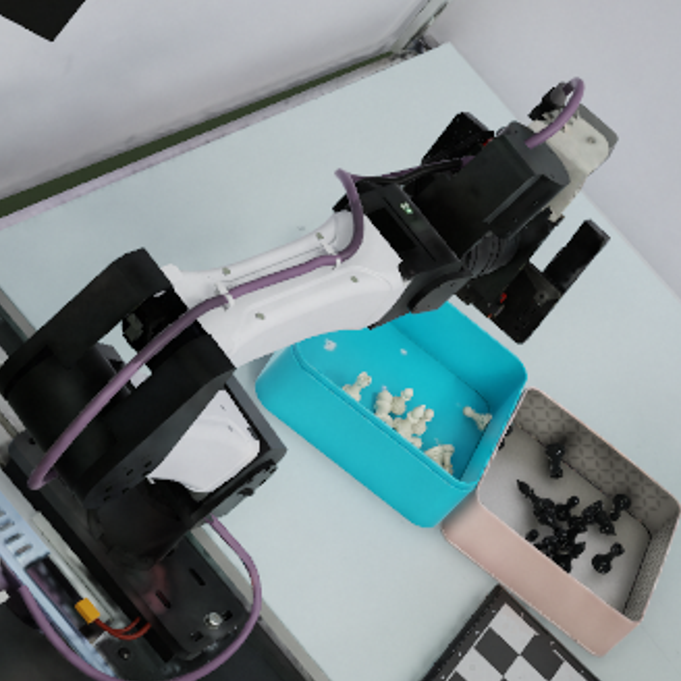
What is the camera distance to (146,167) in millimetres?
2022

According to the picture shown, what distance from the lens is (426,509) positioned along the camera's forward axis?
1.896m

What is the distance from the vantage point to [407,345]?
6.682 feet

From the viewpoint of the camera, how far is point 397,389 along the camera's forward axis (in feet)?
6.542

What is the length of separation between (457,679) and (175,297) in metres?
0.551

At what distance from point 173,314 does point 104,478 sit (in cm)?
10.1

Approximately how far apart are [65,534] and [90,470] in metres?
0.345

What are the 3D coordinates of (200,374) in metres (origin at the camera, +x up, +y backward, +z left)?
(-0.019, -1.335, 0.078)

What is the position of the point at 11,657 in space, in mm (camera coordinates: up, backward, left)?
(-211, -1613, 219)

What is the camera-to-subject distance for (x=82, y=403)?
1.365 m

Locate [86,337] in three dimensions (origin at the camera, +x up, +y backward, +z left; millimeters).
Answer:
(2, -1359, 143)

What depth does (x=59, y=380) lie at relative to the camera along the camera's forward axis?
1.368 metres

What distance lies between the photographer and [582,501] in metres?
2.035

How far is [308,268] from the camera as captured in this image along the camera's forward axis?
142.7cm

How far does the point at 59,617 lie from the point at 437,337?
1.663 ft

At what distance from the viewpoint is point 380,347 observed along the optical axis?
2.015 metres
